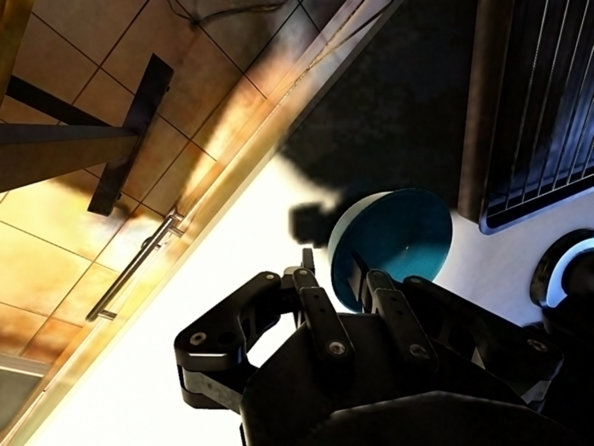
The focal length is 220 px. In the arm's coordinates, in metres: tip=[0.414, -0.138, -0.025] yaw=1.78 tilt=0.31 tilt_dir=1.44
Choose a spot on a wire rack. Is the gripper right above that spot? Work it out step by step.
Wire rack: at (558, 42)
Where the gripper would land: (312, 241)
Error right in the picture ≈ 0.178 m
Error up in the picture ≈ 0.164 m
Picture right, in the arm's axes = (cos(yaw), sin(yaw)) = (cos(1.78), sin(1.78)) = (-0.208, 0.978)
Picture up, in the arm's axes = (-sin(yaw), cos(yaw)) = (-0.978, -0.208)
Move = error right · picture right + error up · picture up = 0.178 · (-0.208, 0.978) + 0.164 · (-0.978, -0.208) = (-0.197, 0.140) m
Goal = tip + move = (0.414, -0.138) + (-0.197, 0.140) = (0.217, 0.002) m
Distance to move = √((-0.197)² + 0.140²) = 0.242 m
Lined up (within 0.02 m)? 0.242 ≥ 0.02, so no
